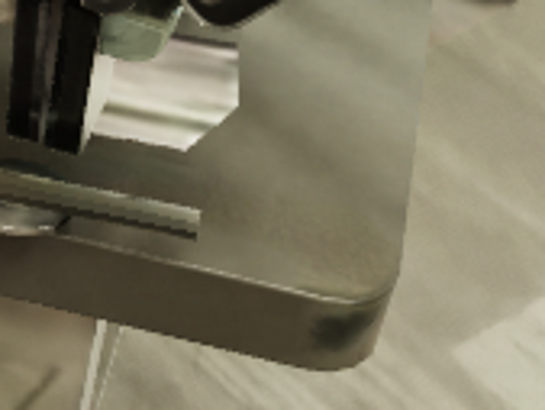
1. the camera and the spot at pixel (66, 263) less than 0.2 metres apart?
no
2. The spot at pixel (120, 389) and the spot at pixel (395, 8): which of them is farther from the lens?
the spot at pixel (120, 389)
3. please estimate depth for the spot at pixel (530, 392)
1.41 metres
